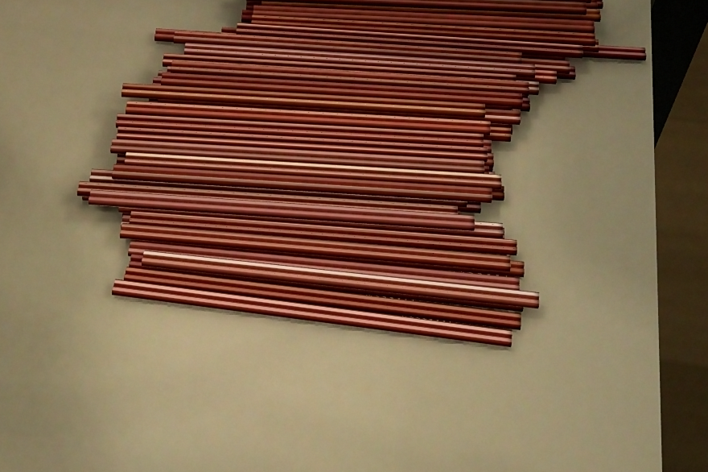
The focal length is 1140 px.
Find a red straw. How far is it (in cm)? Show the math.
Location: (277, 87)
Edge pixels: (161, 79), (522, 100)
Apparent span = sqrt((522 - 161)^2 + (100 - 79)^2) = 362 px
Actual span ≈ 13.0 cm
Depth = focal length * actual span / apparent span = 1140 * 13.0 / 362 = 40.9 cm
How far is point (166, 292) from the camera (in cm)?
37.3
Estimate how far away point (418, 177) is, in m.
0.393
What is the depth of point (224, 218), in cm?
38.6
